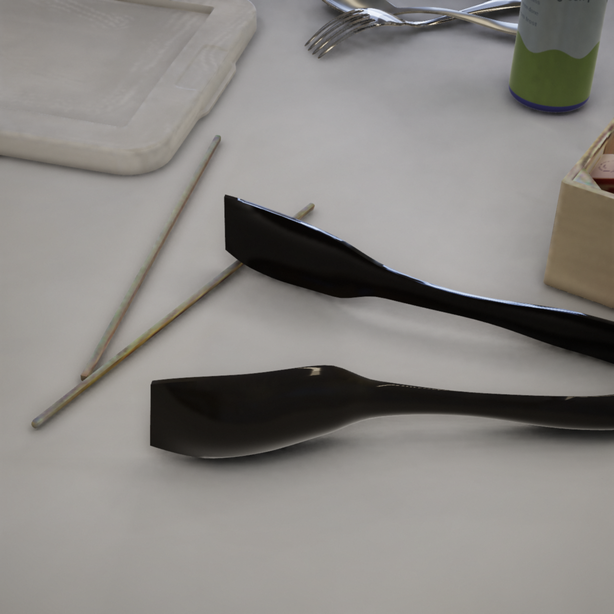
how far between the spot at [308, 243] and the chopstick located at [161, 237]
8.4 cm

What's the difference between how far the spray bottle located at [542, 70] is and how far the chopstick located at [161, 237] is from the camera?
11.1 cm

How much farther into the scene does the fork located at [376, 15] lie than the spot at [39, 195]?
14.9 cm

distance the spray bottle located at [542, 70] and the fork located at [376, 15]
13.0 cm

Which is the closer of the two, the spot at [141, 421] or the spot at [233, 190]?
the spot at [141, 421]

